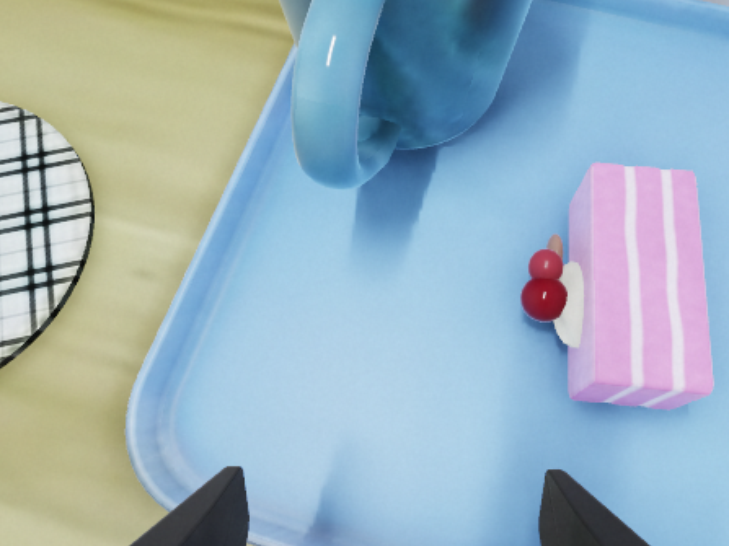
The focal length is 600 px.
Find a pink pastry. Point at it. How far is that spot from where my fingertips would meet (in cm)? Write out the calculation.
Where the fingertips would meet: pixel (394, 494), depth ≈ 10.8 cm
Pink pastry: pixel (654, 266), depth ≈ 16.0 cm
Ahead = object depth − fingertip depth = 16.0 − 10.8 = 5.2 cm
Right of the fingertips ≈ 6.9 cm
Down from the fingertips ≈ -4.2 cm
Total distance = √(ahead² + right² + down²) = √(5.2² + 6.9² + (-4.2)²) = 9.6 cm
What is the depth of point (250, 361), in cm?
17.8
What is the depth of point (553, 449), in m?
0.169
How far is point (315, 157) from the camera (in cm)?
12.8
